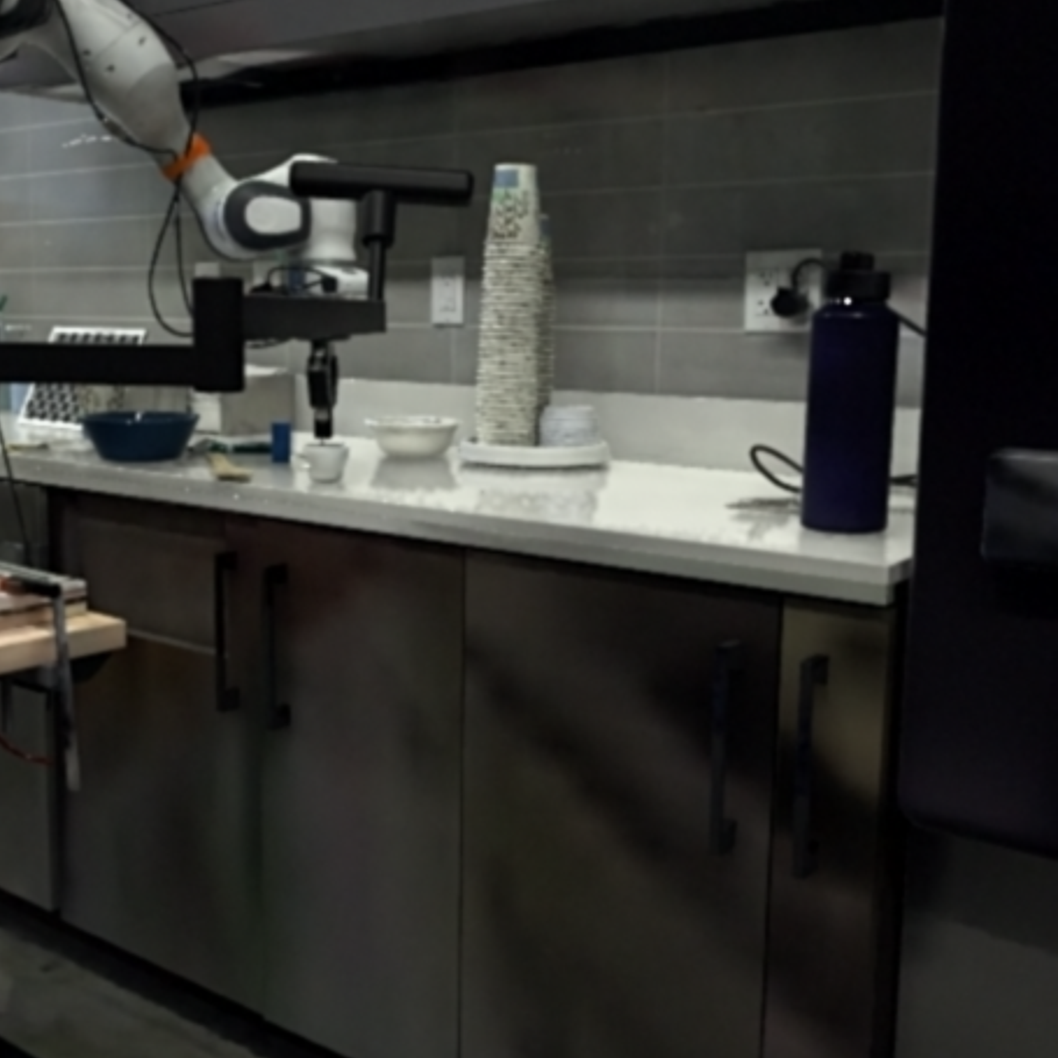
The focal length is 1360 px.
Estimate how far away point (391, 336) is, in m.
2.414
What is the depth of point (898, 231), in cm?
182.9
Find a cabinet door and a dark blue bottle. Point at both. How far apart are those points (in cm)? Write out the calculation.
Cabinet door: at (656, 1003), depth ≈ 147.9 cm
Dark blue bottle: at (842, 426), depth ≈ 140.1 cm
Difference in the image plane ≈ 64.6 cm
Depth difference = 147.9 - 140.1 = 7.8 cm
Distance = √(difference in the image plane² + depth difference²) = √(64.6² + 7.8²) = 65.1 cm
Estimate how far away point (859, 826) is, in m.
1.309
